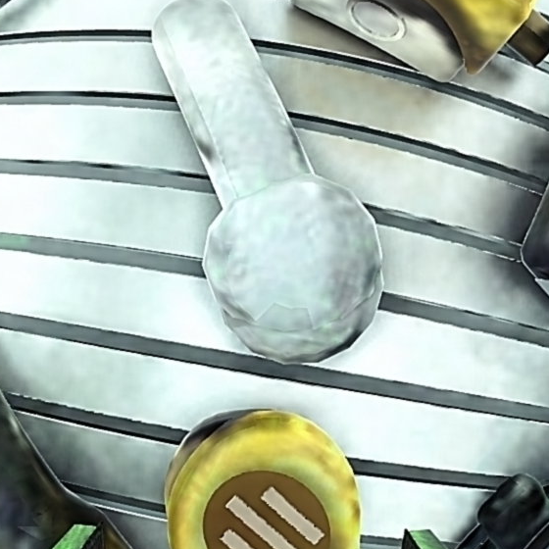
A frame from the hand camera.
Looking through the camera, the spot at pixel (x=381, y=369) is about 16.1 cm away.
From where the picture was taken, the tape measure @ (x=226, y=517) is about 11.2 cm away.
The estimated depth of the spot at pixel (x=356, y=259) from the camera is 13.3 cm.
